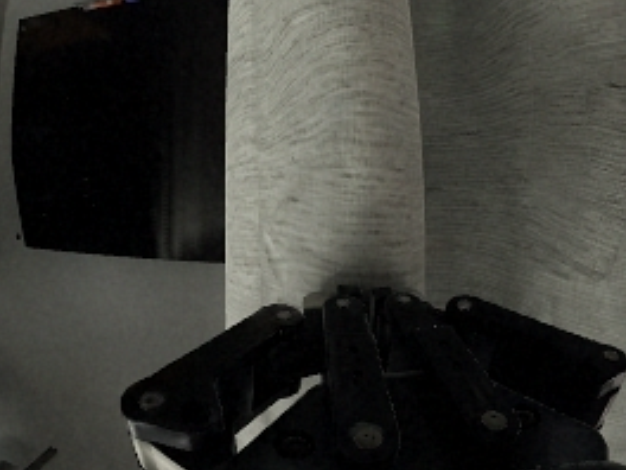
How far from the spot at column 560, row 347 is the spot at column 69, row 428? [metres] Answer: 1.95m.
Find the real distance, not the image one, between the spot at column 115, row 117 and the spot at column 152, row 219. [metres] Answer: 0.37m.
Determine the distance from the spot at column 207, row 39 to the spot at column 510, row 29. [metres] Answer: 1.21m.
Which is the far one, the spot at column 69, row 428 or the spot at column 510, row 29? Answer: The spot at column 69, row 428.
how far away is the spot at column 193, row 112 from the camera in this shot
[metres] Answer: 1.24m.
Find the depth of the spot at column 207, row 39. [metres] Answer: 1.20m.
